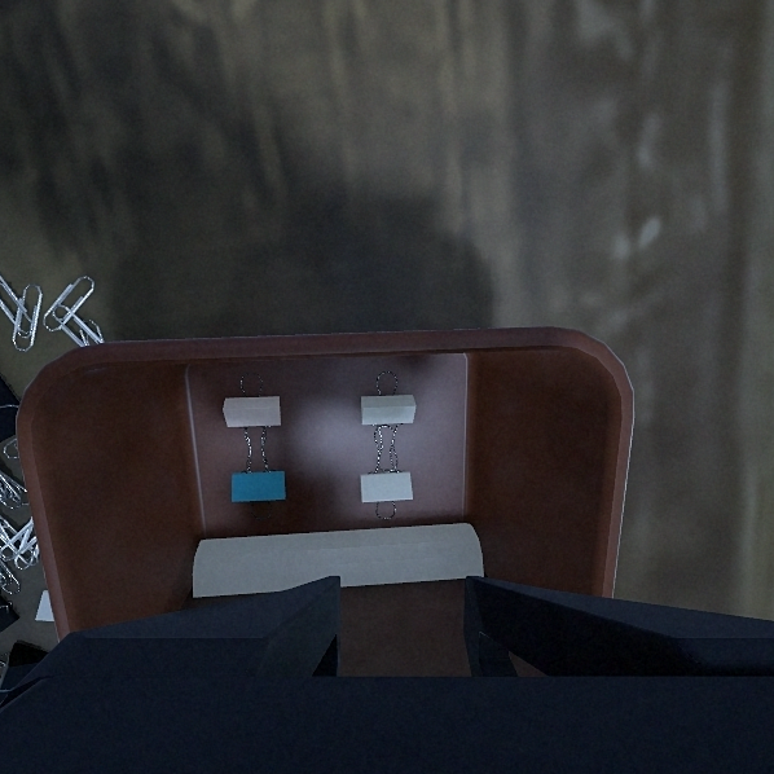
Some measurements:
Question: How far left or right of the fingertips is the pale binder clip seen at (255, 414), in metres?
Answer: Looks like 0.048 m left.

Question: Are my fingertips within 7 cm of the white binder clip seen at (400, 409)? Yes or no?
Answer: No.

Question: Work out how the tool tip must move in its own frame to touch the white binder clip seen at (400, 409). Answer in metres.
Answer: It's 0.005 m right, 0.032 m up and 0.085 m forward.

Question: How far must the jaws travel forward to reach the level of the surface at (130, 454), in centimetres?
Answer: It's 4.0 cm.

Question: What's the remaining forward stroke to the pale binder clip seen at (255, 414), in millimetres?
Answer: I'd say 82 mm.

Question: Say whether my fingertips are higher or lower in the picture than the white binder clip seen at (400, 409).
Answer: In the picture, the fingertips appear lower than the white binder clip seen at (400, 409).

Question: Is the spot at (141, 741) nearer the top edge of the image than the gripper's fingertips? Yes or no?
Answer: No.

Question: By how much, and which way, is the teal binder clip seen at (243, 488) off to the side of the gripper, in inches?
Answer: I'd say 2.1 in left.

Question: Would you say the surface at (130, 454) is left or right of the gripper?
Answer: Left, that's it.

